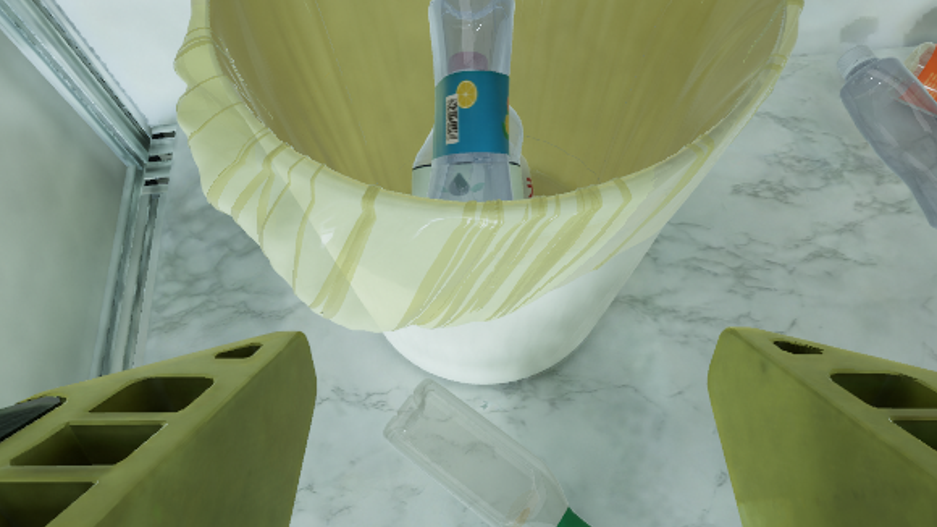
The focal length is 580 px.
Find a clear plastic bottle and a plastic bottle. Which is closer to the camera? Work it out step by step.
Clear plastic bottle: at (530, 500), depth ≈ 39.1 cm
Plastic bottle: at (469, 52), depth ≈ 32.8 cm
Compare the depths: 32.8 < 39.1
Answer: plastic bottle
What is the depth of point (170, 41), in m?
0.534
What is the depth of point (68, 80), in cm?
52.7
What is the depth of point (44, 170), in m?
0.504
